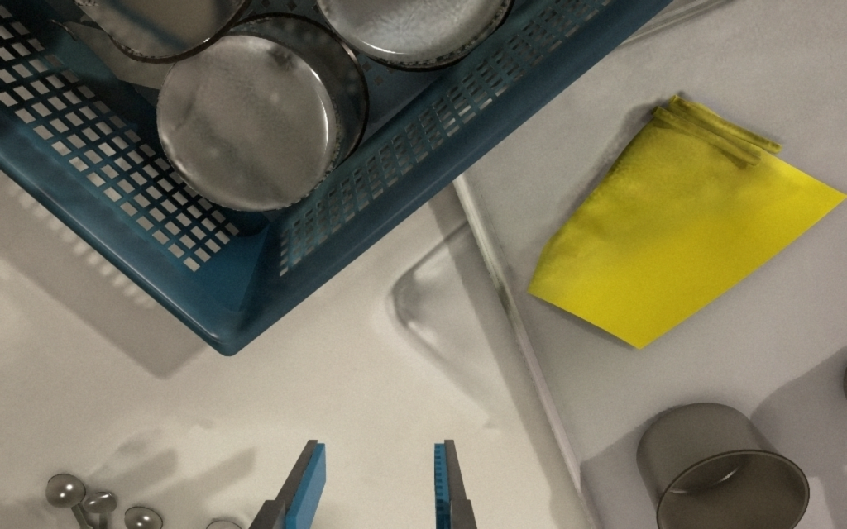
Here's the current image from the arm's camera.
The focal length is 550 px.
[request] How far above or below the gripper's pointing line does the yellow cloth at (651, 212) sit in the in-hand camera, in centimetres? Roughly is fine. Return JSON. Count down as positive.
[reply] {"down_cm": -9}
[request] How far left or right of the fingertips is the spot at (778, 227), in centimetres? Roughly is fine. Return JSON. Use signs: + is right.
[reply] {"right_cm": 21}
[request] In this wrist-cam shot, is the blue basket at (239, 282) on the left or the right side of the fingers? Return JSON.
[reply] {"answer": "left"}
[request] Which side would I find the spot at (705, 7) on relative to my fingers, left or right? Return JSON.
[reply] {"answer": "right"}
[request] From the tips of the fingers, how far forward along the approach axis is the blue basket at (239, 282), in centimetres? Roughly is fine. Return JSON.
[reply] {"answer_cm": 7}
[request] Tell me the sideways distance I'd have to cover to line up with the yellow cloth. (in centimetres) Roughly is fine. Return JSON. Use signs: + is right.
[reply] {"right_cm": 14}
